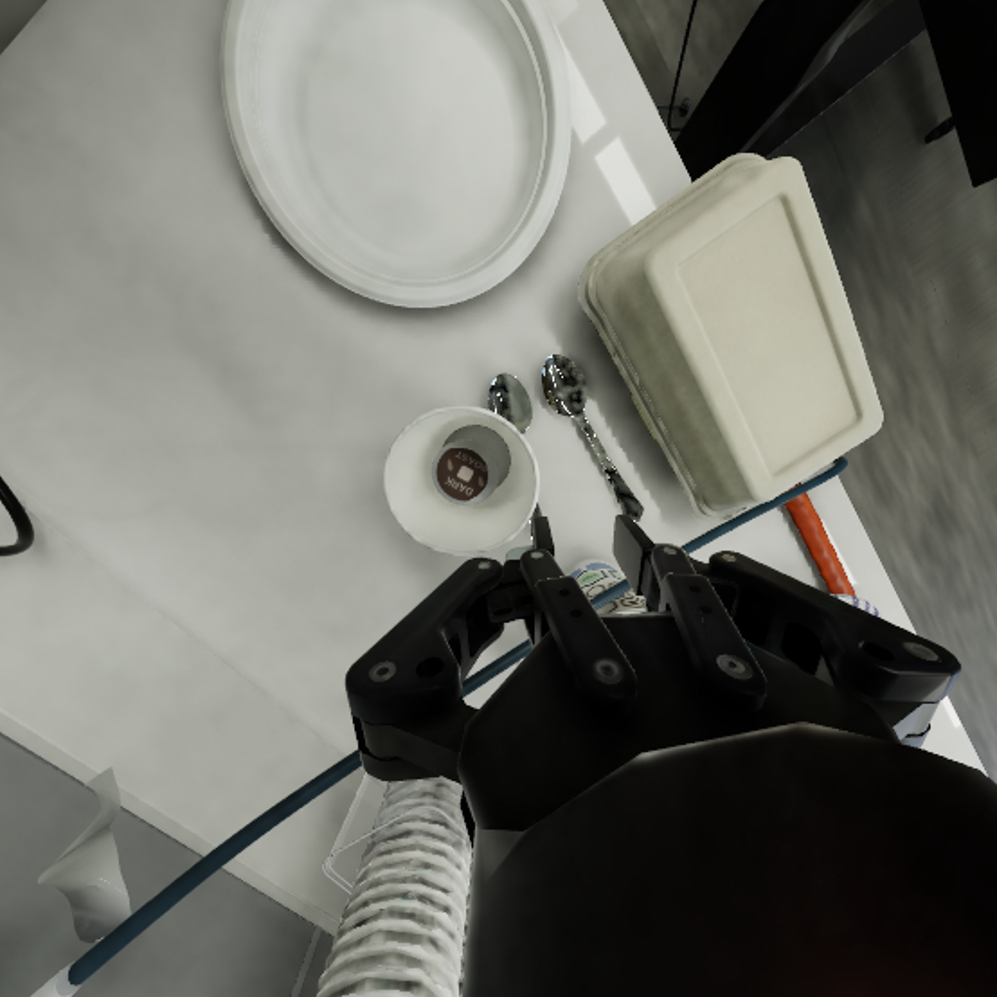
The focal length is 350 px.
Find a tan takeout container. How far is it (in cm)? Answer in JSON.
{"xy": [706, 279], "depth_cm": 21.9}
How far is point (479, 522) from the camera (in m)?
0.249
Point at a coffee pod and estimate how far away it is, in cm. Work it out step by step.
Location: (467, 461)
Edge pixels: (432, 472), (498, 472)
Apparent size = 498 - 432 = 66 px
Physical size ~ 4.9 cm
Depth = focal length * physical size / apparent size = 350 * 4.9 / 66 = 26.0 cm
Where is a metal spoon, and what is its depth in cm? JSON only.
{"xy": [567, 380], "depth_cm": 29.4}
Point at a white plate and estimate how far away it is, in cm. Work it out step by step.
Location: (432, 121)
Edge pixels: (224, 116), (572, 116)
Apparent size = 572 - 224 = 348 px
Physical size ~ 22.6 cm
Depth = focal length * physical size / apparent size = 350 * 22.6 / 348 = 22.7 cm
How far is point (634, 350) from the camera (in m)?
0.252
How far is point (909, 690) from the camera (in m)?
0.074
